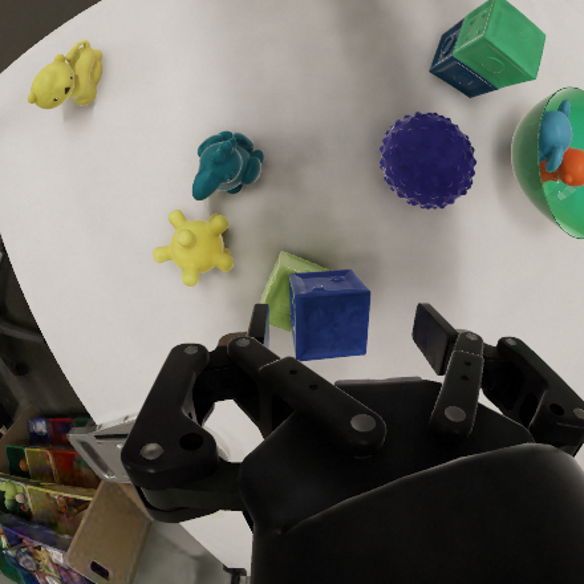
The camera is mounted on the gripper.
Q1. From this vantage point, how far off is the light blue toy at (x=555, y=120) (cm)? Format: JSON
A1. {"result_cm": 17.3}

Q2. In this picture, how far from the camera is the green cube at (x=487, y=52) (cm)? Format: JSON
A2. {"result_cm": 16.0}

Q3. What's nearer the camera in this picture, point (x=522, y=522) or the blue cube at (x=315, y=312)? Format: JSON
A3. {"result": "point (x=522, y=522)"}

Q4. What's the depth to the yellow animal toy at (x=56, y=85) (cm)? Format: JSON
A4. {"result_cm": 17.9}

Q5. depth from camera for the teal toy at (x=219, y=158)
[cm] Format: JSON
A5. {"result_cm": 21.2}

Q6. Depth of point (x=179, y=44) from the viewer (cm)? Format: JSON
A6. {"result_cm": 23.0}

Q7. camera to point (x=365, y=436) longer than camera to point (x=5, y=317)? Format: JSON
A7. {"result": false}

